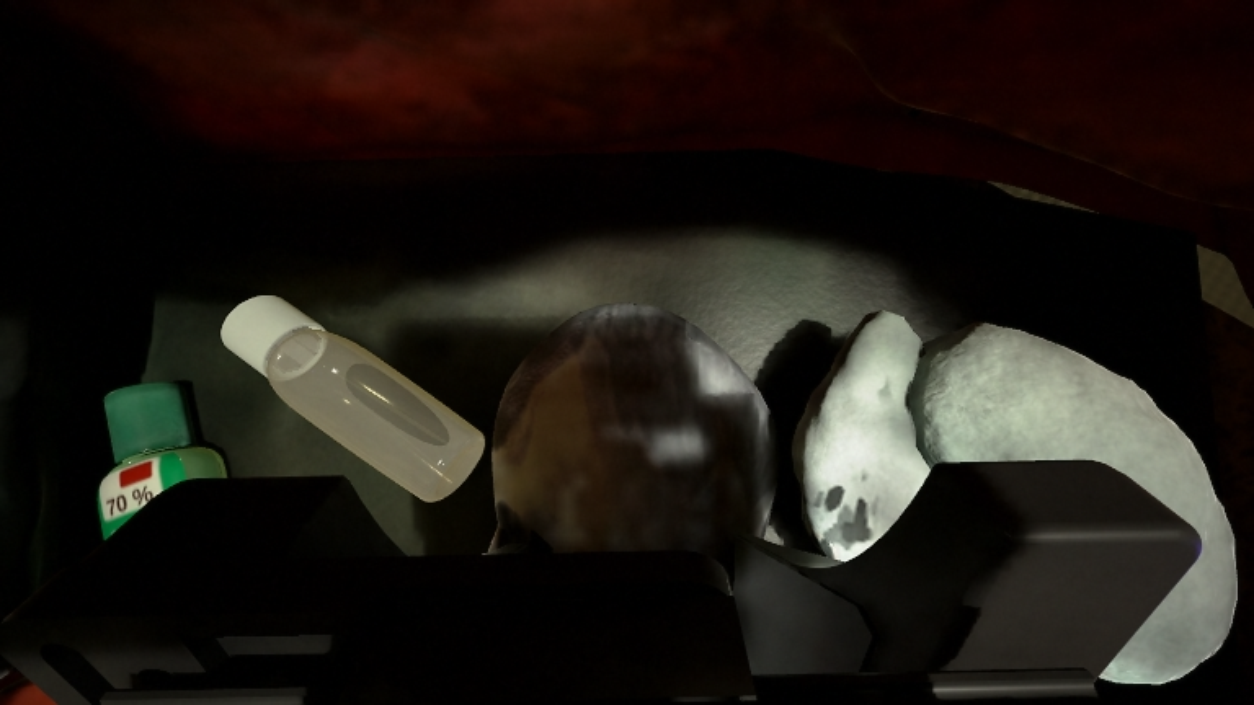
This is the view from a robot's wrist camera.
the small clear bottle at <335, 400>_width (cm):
2.9
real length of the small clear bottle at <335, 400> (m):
0.076
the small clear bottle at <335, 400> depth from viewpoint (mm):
151
